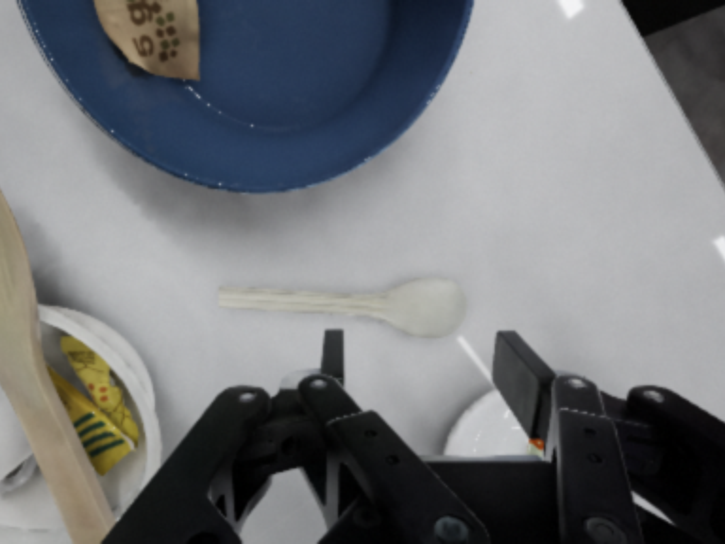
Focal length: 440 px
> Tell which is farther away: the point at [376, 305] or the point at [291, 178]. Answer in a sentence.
Comparing the point at [291, 178] and the point at [376, 305], the more distant object is the point at [376, 305].
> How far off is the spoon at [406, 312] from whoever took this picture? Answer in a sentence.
The z-distance from the camera to the spoon at [406, 312] is 0.265m.
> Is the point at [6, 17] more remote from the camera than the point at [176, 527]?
Yes
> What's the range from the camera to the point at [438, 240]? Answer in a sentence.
The point at [438, 240] appears at a camera distance of 0.263m.
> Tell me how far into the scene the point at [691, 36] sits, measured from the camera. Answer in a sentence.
The camera is separated from the point at [691, 36] by 1.023m.
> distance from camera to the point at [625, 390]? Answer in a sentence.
The depth at the point at [625, 390] is 0.292m.
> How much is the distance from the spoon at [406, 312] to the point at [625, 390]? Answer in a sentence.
The estimated distance from the point at [625, 390] to the spoon at [406, 312] is 0.159m.
